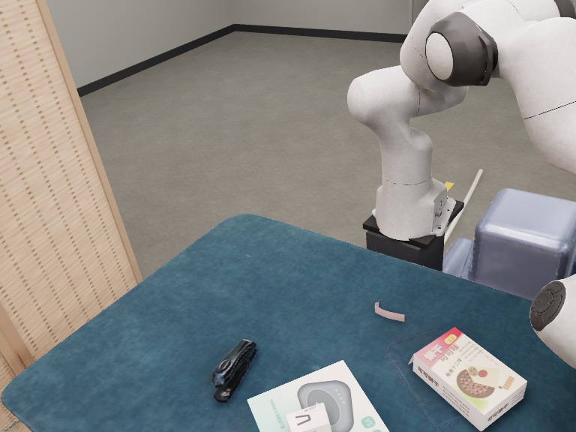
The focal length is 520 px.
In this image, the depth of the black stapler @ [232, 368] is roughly 0.89 meters.
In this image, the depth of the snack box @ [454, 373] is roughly 0.84 meters.
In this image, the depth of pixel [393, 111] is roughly 1.04 meters.
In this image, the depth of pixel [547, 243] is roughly 1.12 meters.
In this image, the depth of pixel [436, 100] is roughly 1.03 meters.
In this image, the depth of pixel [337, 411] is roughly 0.76 meters.
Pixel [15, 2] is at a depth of 1.24 meters.
